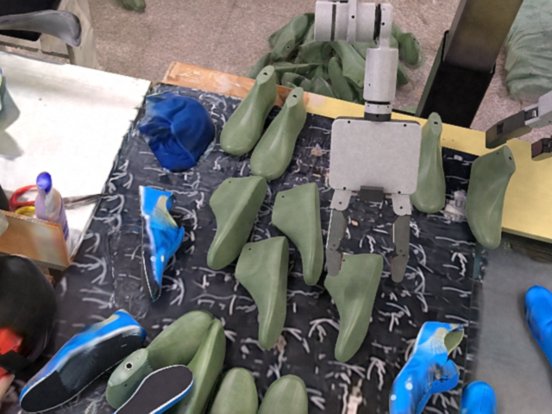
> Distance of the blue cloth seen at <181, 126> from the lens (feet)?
5.4 feet.
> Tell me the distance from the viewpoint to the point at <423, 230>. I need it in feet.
5.3 feet.
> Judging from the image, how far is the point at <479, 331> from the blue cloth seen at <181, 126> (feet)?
2.5 feet.
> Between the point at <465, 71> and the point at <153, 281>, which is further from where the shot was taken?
The point at <465, 71>.
